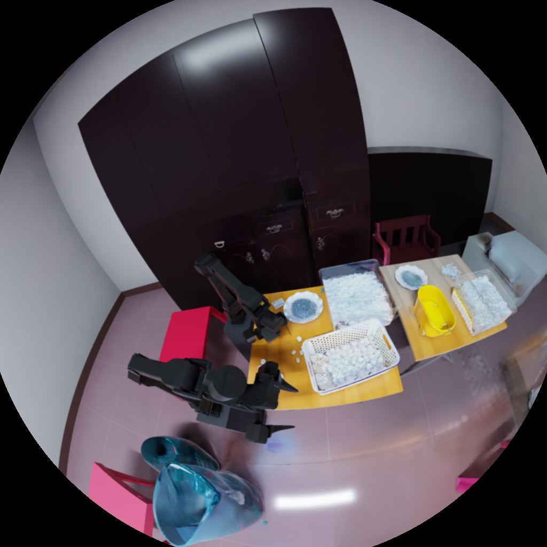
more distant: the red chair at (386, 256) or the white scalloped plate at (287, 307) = red chair
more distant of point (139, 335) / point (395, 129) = point (139, 335)
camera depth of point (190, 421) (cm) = 102.5
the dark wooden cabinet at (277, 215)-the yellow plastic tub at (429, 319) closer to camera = yellow plastic tub
